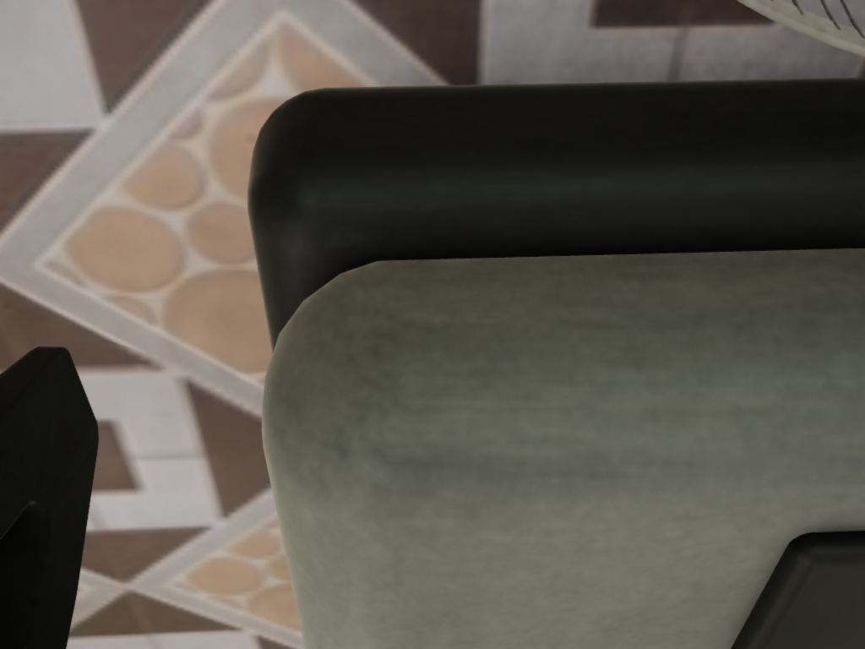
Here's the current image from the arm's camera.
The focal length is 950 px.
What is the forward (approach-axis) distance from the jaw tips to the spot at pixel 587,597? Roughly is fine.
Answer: 7 cm
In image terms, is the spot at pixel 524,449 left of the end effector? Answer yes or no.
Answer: No
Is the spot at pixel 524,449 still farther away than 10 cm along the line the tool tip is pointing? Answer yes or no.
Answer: No
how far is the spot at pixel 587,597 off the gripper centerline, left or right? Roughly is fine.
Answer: Right: 3 cm
